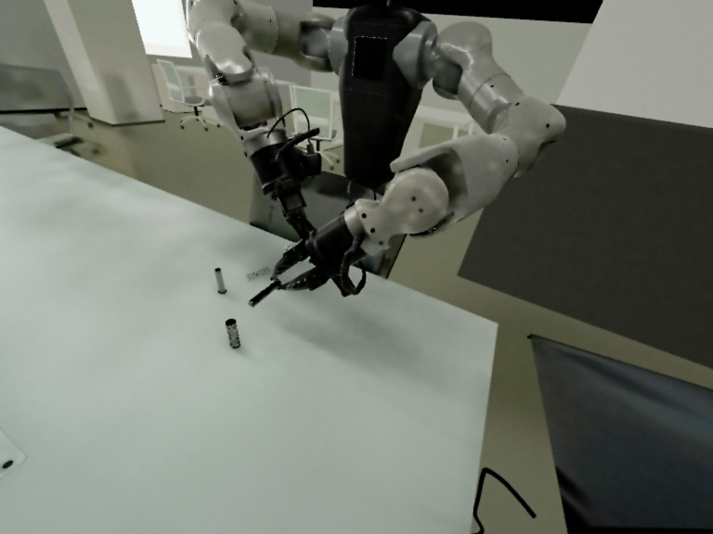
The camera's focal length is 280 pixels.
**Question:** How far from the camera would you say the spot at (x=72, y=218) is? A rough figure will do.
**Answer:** Depth: 0.74 m.

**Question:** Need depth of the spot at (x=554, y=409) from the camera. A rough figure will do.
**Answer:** Approximately 0.30 m.

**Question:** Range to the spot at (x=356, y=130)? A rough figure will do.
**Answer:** Its depth is about 0.80 m.

